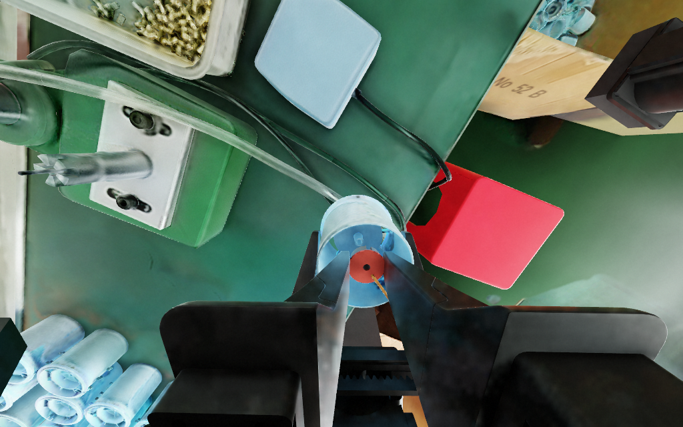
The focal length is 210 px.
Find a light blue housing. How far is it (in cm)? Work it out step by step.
Pixel: (95, 362)
Opposite edges: (72, 347), (95, 380)
Size in the image = √((95 - 72)² + (380 - 347)²) = 40 px
True size ≈ 5.1 cm
Distance = focal length · true size / size in the image = 210 · 5.1 / 40 = 26.8 cm
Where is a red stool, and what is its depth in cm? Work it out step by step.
Pixel: (473, 239)
Opposite edges: (462, 274), (500, 182)
Size in the image = √((500 - 462)² + (274 - 182)²) = 100 px
True size ≈ 25.5 cm
Distance = focal length · true size / size in the image = 210 · 25.5 / 100 = 53.5 cm
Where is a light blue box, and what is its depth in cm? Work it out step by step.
Pixel: (322, 68)
Opposite edges: (272, 20), (358, 83)
Size in the image = √((358 - 272)² + (83 - 20)²) = 107 px
True size ≈ 8.3 cm
Distance = focal length · true size / size in the image = 210 · 8.3 / 107 = 16.3 cm
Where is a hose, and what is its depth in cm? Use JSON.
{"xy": [141, 105], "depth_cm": 14.3}
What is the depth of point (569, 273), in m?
1.088
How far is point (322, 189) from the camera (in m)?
0.168
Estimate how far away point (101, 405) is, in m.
0.256
